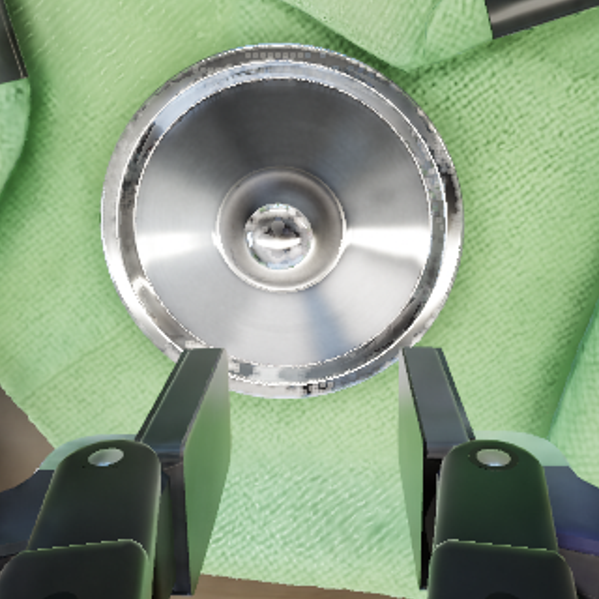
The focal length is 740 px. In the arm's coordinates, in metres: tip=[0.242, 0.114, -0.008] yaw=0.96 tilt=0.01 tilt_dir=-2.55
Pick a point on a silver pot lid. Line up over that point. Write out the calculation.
Silver pot lid: at (257, 197)
Spot straight below the gripper: (325, 288)
Error right in the picture ≈ -0.018 m
Error up in the picture ≈ 0.025 m
Picture right, in the arm's axes = (cos(yaw), sin(yaw)) = (cos(0.96), sin(0.96)) = (0.574, 0.819)
Picture up, in the arm's axes = (-sin(yaw), cos(yaw)) = (-0.819, 0.574)
Move = error right * picture right + error up * picture up = -0.018 * (0.574, 0.819) + 0.025 * (-0.819, 0.574) = (-0.031, 0.000) m
New position = tip + move = (0.242, 0.114) + (-0.031, 0.000) = (0.211, 0.114) m
Distance to move = sqrt((-0.031)^2 + 0.000^2) = 0.031 m
Lined up before moving (within 0.02 m)? 0.031 >= 0.02, so no
